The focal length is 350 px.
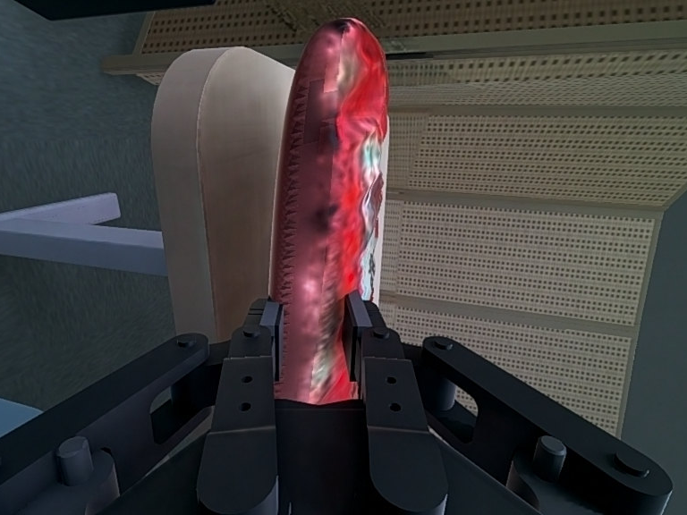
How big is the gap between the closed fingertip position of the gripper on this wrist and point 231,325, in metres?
0.059

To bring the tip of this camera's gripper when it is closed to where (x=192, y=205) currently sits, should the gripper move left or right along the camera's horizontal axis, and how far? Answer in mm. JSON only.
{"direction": "left", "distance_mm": 54}

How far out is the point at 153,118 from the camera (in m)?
0.147

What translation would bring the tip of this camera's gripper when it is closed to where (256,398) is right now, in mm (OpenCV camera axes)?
(-6, 5, -76)

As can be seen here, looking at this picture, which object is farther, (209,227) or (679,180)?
(679,180)

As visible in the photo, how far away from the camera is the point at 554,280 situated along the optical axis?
152.6 cm

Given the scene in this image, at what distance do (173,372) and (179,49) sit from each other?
38.83 inches

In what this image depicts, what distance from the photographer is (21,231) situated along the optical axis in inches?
23.66

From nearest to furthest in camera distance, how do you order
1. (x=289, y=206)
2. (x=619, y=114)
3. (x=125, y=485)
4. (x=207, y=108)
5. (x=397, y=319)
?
(x=125, y=485)
(x=289, y=206)
(x=207, y=108)
(x=619, y=114)
(x=397, y=319)

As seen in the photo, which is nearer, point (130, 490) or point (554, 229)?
point (130, 490)

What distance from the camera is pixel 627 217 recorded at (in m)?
1.441

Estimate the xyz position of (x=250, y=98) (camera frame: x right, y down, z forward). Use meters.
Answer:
(-0.049, -0.082, 0.180)

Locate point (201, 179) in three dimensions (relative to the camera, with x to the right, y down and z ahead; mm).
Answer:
(-61, -34, 147)

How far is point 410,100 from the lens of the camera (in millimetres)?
1095

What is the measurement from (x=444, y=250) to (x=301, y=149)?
155.9 centimetres

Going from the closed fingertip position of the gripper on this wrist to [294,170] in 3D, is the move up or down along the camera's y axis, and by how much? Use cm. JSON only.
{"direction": "up", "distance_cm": 5.4}

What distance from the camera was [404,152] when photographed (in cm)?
138.5

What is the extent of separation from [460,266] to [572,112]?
713mm

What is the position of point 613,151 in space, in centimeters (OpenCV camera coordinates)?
(89.1, -35.3, 121.6)

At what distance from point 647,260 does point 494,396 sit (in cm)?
178.4

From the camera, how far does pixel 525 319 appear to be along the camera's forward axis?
157.2cm

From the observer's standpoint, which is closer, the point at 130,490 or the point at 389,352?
the point at 130,490

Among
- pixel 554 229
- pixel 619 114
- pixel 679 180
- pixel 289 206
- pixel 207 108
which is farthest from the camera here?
pixel 554 229

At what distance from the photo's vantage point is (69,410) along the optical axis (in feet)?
0.238

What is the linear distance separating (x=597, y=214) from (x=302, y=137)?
66.73 inches

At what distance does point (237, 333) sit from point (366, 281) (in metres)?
0.074

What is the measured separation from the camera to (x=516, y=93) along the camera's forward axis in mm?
959
